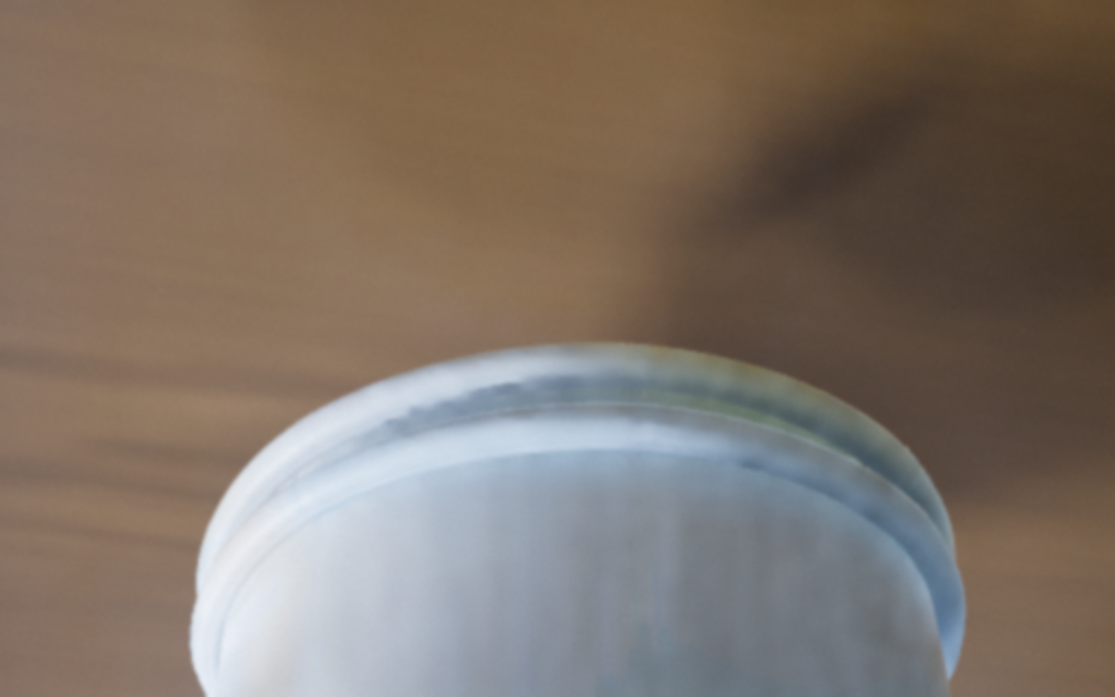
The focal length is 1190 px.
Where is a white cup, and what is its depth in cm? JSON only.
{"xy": [538, 565], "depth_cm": 7.4}
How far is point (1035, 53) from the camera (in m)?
0.103
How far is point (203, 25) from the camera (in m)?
0.099
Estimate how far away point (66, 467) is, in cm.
13.8
